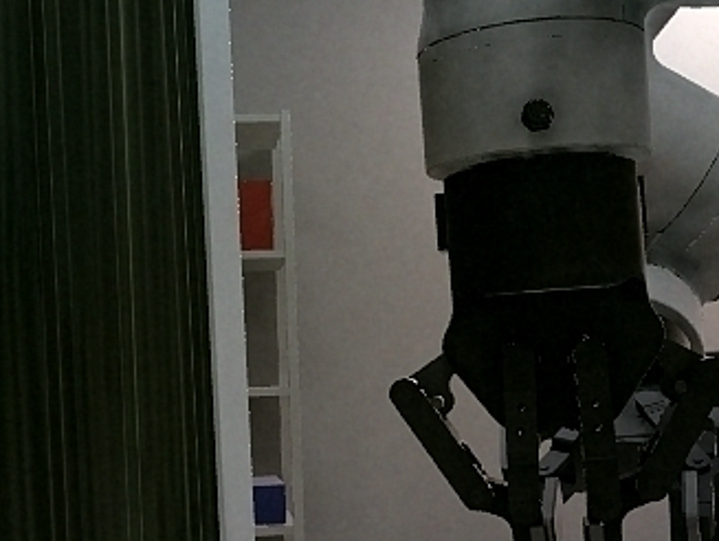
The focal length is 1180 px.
The spot at x=702, y=410 lies at roughly 44.0 cm from the camera.
The 3D distance between the spot at x=645, y=484 and the spot at x=517, y=407 comes to 5.5 cm.
The spot at x=629, y=45 is at a depth of 43.8 cm.
The actual distance between the spot at x=629, y=45 and the spot at x=480, y=20 is close to 5.6 cm.
The estimated distance from the spot at x=596, y=434 to the spot at x=561, y=146 is 10.8 cm.
The depth of the spot at x=596, y=434 is 44.0 cm.
